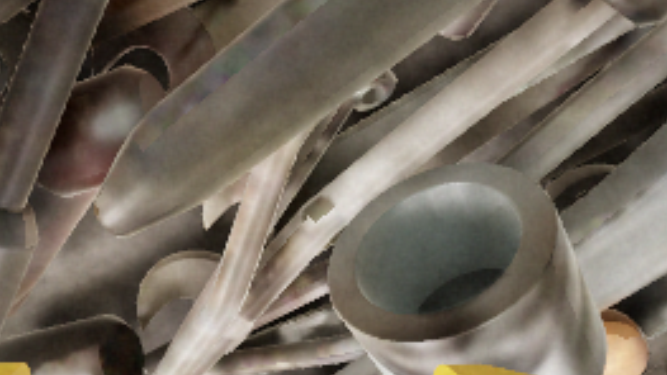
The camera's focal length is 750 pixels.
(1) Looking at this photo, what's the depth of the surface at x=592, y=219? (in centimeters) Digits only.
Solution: 15.0
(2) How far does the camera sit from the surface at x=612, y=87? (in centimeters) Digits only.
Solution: 14.3
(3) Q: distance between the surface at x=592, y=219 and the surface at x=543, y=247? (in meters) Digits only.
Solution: 0.043
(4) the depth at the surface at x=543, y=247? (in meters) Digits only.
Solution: 0.111
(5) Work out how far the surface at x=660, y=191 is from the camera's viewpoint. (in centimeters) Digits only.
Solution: 14.5
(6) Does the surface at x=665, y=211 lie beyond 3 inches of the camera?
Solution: Yes
